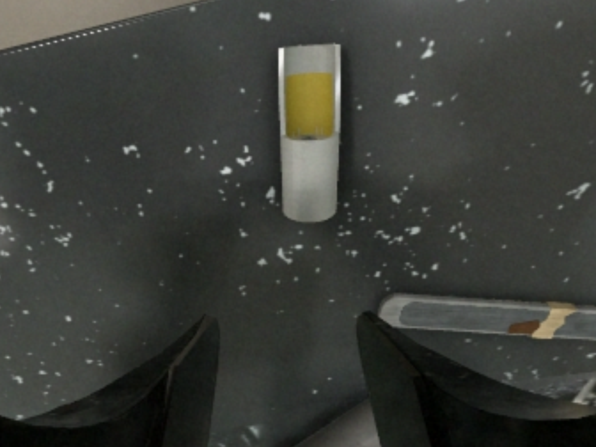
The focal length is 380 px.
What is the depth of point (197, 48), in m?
0.13
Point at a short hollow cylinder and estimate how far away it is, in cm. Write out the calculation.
Position in the image: (298, 78)
Endpoints: (309, 44), (309, 221)
Size in pixels = 221 - 44 = 177 px
Actual size ≈ 6.1 cm
Depth = focal length × actual size / size in pixels = 380 × 6.1 / 177 = 13.1 cm
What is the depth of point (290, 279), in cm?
18.5
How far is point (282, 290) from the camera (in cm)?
18.8
